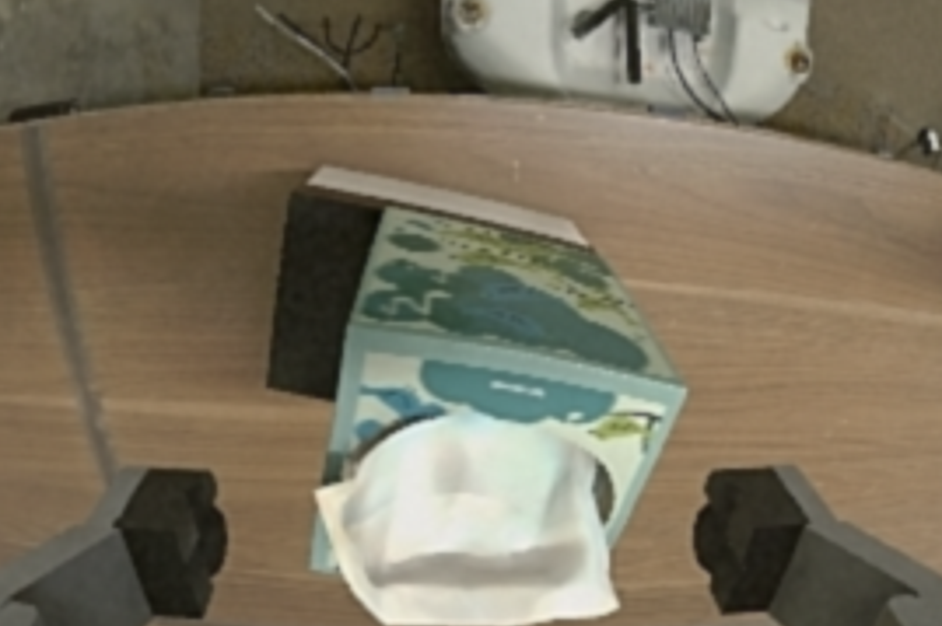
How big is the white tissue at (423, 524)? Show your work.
Real size ~ 8.6 cm
Edge pixels: (329, 532), (594, 510)
Size in pixels = sqrt((594 - 329)**2 + (532 - 510)**2) = 266 px
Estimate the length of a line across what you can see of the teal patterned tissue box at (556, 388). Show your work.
Real size ~ 11.0 cm
Edge pixels: (344, 344), (675, 413)
Size in pixels = sqrt((675 - 344)**2 + (413 - 344)**2) = 338 px
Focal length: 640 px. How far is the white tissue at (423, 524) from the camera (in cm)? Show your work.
Distance = focal length * real size / size in pixels = 640 * 8.6 / 266 = 20.7 cm
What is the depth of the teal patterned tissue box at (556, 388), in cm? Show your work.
Distance = focal length * real size / size in pixels = 640 * 11.0 / 338 = 20.8 cm
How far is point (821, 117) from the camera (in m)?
1.099
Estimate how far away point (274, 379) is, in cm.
34.7
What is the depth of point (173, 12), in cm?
92.6
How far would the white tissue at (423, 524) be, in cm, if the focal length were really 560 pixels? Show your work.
Distance = focal length * real size / size in pixels = 560 * 8.6 / 266 = 18.1 cm
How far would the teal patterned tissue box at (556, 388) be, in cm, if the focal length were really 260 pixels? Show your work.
Distance = focal length * real size / size in pixels = 260 * 11.0 / 338 = 8.5 cm
